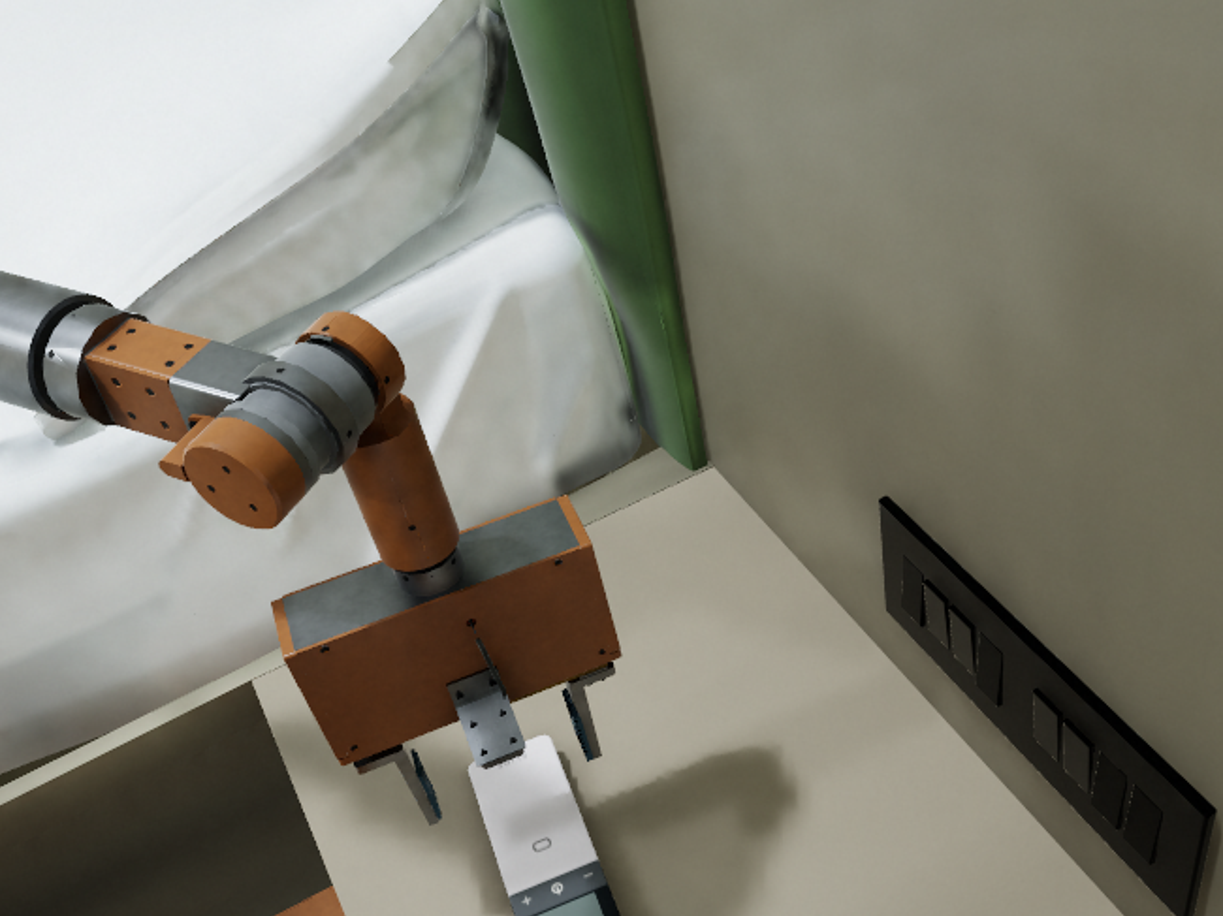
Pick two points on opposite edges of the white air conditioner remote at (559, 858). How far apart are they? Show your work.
Physical size ~ 5.4 cm
Opposite edges: (504, 880), (592, 846)
Apparent size = sqrt((592 - 504)**2 + (880 - 846)**2) = 94 px
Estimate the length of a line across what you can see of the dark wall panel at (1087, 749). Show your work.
Physical size ~ 26.5 cm
Opposite edges: (880, 530), (1203, 871)
Apparent size = sqrt((1203 - 880)**2 + (871 - 530)**2) = 470 px
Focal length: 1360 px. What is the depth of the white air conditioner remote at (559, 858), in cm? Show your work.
Depth = focal length * physical size / apparent size = 1360 * 5.4 / 94 = 78.1 cm
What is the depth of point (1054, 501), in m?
0.630
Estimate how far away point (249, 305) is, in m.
0.894
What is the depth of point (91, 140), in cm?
97.1
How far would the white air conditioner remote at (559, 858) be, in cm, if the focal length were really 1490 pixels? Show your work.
Depth = focal length * physical size / apparent size = 1490 * 5.4 / 94 = 85.6 cm
